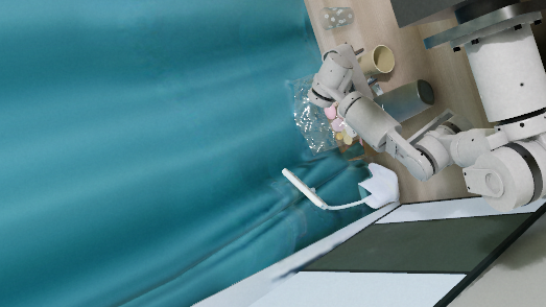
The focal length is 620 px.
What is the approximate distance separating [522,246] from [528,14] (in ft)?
1.815

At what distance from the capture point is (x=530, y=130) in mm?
797

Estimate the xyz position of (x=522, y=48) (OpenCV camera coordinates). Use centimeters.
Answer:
(33.4, -14.0, 78.9)

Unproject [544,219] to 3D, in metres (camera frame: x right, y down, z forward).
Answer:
(0.587, 0.143, 1.289)

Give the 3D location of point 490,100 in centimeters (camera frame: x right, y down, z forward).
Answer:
(30.0, -7.2, 82.0)

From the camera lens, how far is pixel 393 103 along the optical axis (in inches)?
58.75

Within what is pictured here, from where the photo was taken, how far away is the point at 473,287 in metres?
1.041

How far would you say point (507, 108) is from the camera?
801mm

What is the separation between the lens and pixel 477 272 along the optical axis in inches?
41.69

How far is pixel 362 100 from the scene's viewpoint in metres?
1.206

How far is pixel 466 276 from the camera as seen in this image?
105.6 centimetres

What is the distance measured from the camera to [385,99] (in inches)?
59.49

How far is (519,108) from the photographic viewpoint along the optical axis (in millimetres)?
793
